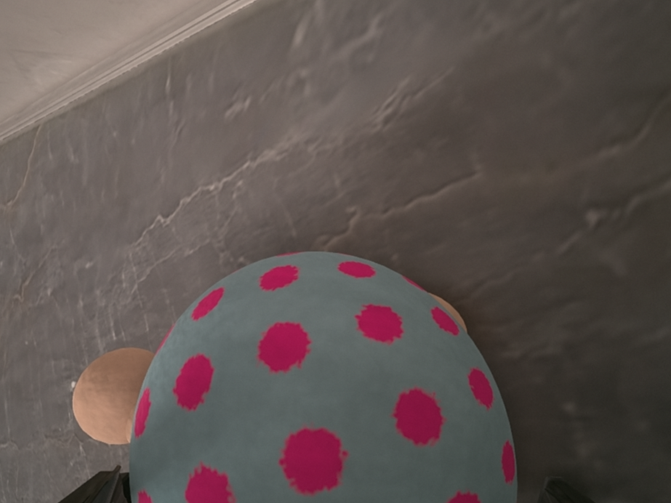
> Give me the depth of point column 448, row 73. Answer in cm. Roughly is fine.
Approximately 13cm
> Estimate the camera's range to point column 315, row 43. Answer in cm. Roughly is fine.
Approximately 16cm
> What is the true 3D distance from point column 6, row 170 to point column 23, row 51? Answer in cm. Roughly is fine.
Approximately 8cm
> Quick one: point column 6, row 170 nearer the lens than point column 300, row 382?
No
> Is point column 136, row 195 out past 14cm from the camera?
Yes
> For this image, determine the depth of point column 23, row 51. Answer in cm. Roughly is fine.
Approximately 26cm
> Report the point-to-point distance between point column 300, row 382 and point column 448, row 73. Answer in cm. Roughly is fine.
Approximately 11cm
